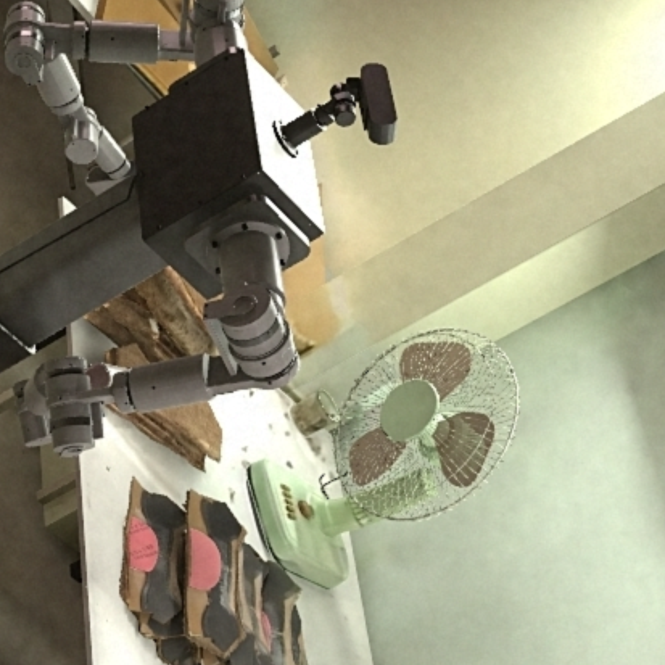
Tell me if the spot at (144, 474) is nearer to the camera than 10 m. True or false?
true
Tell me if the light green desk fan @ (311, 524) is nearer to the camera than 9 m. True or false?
true
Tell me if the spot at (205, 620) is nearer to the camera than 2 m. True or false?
false
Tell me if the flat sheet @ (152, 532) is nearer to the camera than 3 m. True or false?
false
